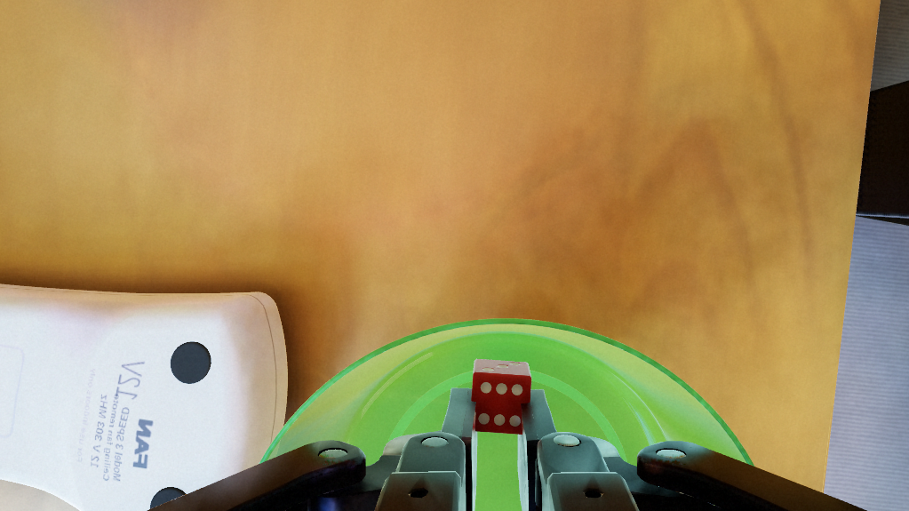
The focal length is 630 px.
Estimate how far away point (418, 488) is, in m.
0.094
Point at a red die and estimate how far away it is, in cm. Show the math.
Location: (501, 404)
Edge pixels: (498, 432), (503, 361)
Apparent size = sqrt((503 - 498)**2 + (432 - 361)**2) = 71 px
True size ~ 1.8 cm
Distance from the camera = focal length * true size / apparent size = 630 * 1.8 / 71 = 16.0 cm
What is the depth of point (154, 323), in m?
0.146
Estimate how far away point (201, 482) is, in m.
0.144
